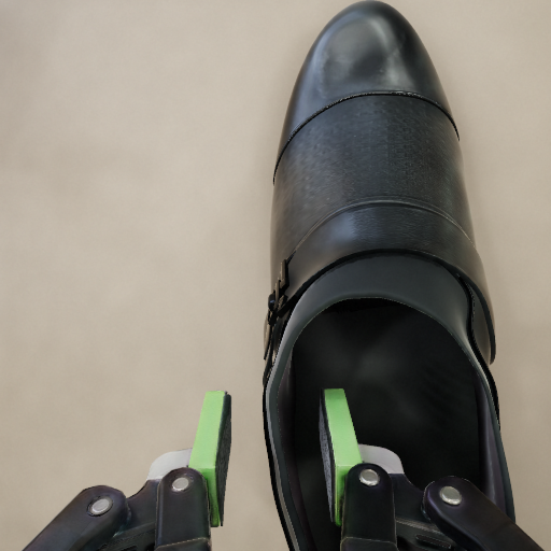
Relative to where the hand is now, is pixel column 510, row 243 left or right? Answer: right
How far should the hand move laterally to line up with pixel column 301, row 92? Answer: right by 1.4 centimetres
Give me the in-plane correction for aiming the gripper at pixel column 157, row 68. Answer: left by 7.3 centimetres and up by 12.9 centimetres
